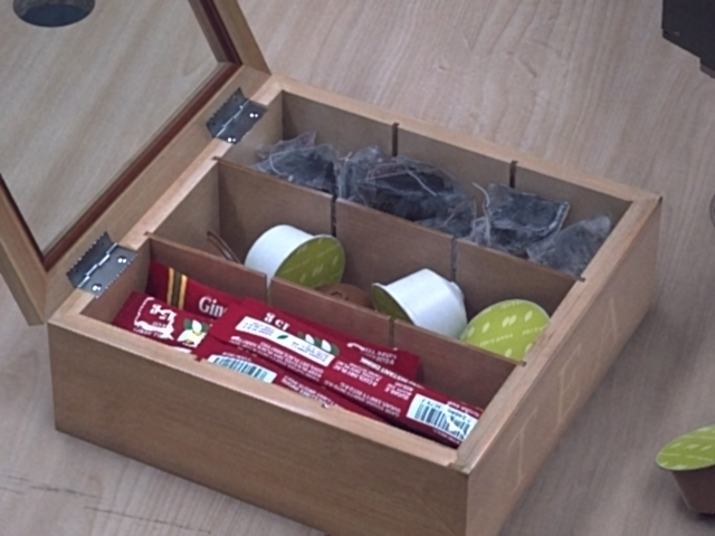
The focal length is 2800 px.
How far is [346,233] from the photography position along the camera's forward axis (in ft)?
4.743

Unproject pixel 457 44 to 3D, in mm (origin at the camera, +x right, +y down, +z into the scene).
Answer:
(59, -133, 1664)

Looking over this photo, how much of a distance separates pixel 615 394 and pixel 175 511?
23.6 centimetres

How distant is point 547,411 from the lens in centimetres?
136.8

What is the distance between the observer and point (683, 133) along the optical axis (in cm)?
159.9

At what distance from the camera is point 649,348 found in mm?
1460

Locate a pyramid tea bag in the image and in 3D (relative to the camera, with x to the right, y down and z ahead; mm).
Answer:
[416, 187], at (30, -42, 1449)

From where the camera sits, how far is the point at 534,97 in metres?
1.624

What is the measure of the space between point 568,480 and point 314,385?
13.8cm

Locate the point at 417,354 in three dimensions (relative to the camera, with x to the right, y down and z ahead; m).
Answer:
(0.029, 0.042, 1.369)

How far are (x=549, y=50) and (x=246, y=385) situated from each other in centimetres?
41.4

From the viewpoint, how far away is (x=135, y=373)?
53.32 inches

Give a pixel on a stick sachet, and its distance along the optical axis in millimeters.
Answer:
[244,328], 1371 millimeters

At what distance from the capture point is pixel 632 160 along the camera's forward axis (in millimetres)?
1580

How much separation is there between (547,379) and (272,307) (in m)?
0.143

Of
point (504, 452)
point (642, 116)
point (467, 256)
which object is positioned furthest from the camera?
point (642, 116)

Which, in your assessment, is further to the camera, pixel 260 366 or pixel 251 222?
pixel 251 222

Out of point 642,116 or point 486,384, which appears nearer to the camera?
point 486,384

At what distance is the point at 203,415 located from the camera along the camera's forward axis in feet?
4.425
